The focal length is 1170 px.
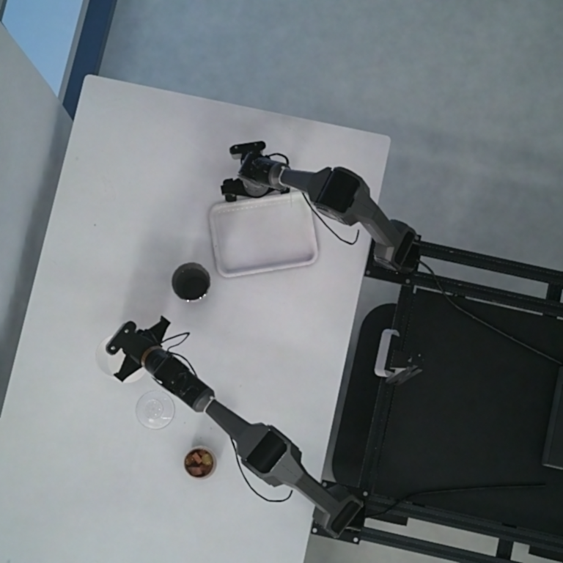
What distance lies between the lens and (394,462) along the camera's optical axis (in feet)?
8.77

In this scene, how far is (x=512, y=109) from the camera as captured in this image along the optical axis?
139.64 inches

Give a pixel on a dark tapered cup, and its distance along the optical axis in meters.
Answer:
[194, 281], 2.636 meters

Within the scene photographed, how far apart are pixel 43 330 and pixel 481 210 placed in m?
1.44

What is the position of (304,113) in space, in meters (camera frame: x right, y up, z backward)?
(0.070, 0.510, -3.551)

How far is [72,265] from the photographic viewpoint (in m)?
2.73

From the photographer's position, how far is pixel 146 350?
2.42m

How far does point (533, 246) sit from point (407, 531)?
0.92 m

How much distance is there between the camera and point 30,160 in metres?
2.67

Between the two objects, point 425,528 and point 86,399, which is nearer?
point 86,399

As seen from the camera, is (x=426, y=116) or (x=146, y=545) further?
(x=426, y=116)

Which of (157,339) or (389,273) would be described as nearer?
(157,339)

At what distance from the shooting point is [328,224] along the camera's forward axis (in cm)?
273.8

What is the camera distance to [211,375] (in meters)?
2.69

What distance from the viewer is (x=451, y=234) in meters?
3.49

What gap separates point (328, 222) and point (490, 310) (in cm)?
43.2

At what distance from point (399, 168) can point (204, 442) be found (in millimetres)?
1231

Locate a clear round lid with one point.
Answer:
(160, 422)

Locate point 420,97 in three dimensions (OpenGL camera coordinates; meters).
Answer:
(0.423, 0.562, -3.555)
